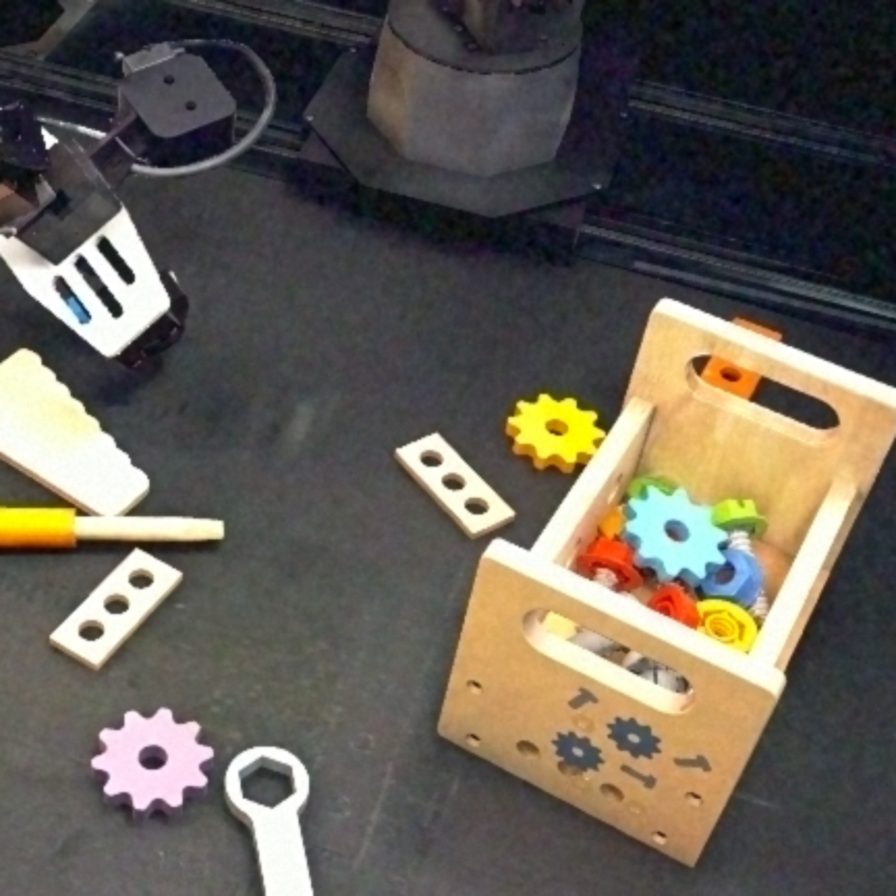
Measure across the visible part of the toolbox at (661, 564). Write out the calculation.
Physical size ≈ 23.9 cm
Edge pixels: (548, 792), (773, 340)
Size in pixels = √((773 - 548)² + (792 - 340)²) = 505 px
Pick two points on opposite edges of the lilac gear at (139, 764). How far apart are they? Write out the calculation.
Physical size ≈ 5.4 cm
Edge pixels: (91, 768), (213, 760)
Size in pixels = √((213 - 91)² + (768 - 760)²) = 122 px
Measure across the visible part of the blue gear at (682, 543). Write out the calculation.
Physical size ≈ 5.3 cm
Edge pixels: (626, 505), (719, 568)
Size in pixels = √((719 - 626)² + (568 - 505)²) = 112 px
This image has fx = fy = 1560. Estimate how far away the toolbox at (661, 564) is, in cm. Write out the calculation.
Distance from the camera = focal length × physical size / size in pixels = 1560 × 23.9 / 505 = 73.8 cm
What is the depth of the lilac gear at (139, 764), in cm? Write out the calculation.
Distance from the camera = focal length × physical size / size in pixels = 1560 × 5.4 / 122 = 69.0 cm
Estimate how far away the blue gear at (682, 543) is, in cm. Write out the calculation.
Distance from the camera = focal length × physical size / size in pixels = 1560 × 5.3 / 112 = 73.8 cm
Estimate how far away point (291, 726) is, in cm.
72.7
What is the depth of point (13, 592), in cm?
77.4
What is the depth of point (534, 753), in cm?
70.5
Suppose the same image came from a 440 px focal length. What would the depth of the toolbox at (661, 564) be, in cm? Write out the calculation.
Distance from the camera = focal length × physical size / size in pixels = 440 × 23.9 / 505 = 20.8 cm
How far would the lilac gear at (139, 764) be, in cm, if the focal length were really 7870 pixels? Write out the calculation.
Distance from the camera = focal length × physical size / size in pixels = 7870 × 5.4 / 122 = 348.3 cm
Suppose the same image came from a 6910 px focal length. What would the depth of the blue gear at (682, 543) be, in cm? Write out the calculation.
Distance from the camera = focal length × physical size / size in pixels = 6910 × 5.3 / 112 = 327.0 cm
